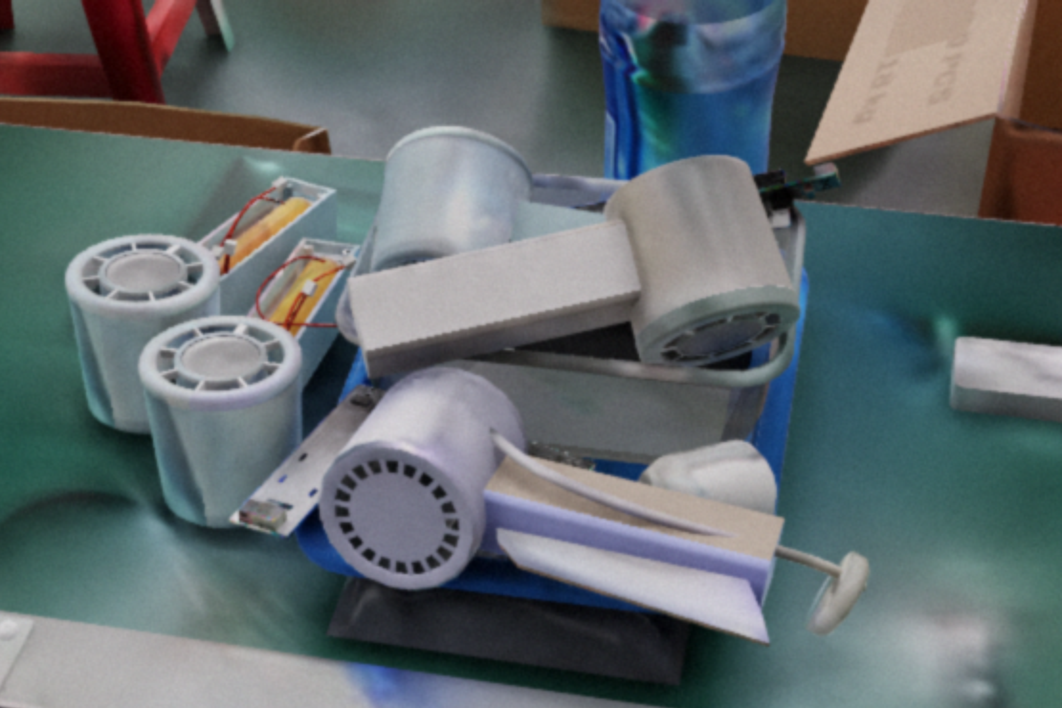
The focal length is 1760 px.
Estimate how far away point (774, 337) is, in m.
0.633
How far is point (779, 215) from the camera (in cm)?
67.4
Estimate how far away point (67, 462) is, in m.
0.688
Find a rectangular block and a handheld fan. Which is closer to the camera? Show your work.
Rectangular block: pixel (1047, 393), depth ≈ 67.9 cm
Handheld fan: pixel (643, 265), depth ≈ 60.7 cm
Comparison: 60.7 < 67.9
Answer: handheld fan
